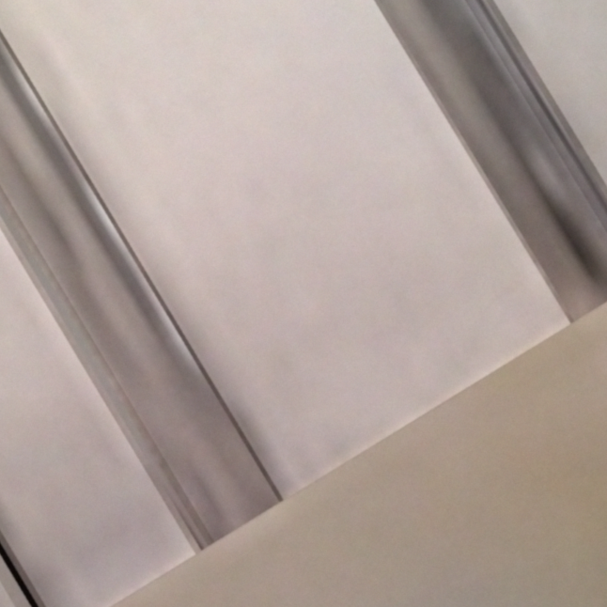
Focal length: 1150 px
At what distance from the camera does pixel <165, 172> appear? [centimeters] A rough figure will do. 10 cm
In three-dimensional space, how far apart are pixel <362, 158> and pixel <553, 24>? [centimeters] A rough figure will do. 2 cm
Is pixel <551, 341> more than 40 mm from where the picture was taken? yes
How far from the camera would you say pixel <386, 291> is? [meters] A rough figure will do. 0.10 m
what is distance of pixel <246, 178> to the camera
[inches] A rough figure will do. 4 in
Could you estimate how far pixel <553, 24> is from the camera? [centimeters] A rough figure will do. 10 cm
